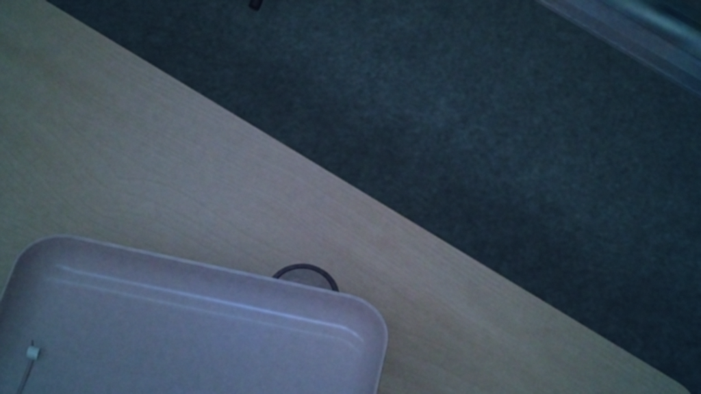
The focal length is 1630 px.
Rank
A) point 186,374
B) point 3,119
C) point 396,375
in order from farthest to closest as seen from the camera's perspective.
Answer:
1. point 3,119
2. point 396,375
3. point 186,374

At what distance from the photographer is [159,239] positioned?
1.038 meters

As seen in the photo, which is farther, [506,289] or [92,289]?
[506,289]

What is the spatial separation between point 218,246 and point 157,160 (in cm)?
7.4

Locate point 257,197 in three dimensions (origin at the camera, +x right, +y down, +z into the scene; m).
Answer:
(-0.060, 0.000, 1.055)

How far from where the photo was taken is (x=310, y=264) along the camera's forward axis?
3.394ft

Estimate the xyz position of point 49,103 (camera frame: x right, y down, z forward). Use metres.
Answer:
(-0.199, -0.062, 1.080)

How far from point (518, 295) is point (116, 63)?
311 mm

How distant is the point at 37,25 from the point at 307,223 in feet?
0.771

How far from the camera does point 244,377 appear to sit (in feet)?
2.973

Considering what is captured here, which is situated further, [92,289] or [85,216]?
[85,216]

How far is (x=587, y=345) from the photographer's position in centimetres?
101.7

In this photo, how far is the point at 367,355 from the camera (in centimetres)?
91.7

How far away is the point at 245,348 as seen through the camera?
3.009 feet

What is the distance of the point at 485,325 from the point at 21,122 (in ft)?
1.088

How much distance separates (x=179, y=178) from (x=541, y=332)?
25.3 centimetres

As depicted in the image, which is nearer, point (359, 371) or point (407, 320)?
point (359, 371)

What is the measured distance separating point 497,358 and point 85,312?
0.259 meters

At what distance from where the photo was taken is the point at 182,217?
1.046 m

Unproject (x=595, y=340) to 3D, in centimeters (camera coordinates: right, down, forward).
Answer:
(15.3, 9.0, 101.9)

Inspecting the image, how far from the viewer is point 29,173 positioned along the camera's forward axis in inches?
41.56

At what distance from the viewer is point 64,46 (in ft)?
3.612

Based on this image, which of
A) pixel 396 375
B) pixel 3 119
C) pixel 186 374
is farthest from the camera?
pixel 3 119
